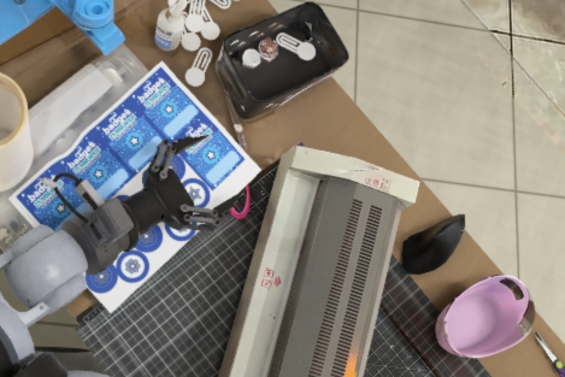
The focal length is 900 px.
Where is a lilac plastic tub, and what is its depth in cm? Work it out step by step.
Pixel: (486, 316)
Endpoints: (438, 342), (531, 296)
Size in pixels = √((531 - 438)² + (342 - 296)²) = 104 px
True size ≈ 15.4 cm
Distance from the camera = focal length · true size / size in pixels = 900 · 15.4 / 104 = 133.3 cm
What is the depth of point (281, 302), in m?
1.253
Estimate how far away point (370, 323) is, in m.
1.269
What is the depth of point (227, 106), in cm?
140.2
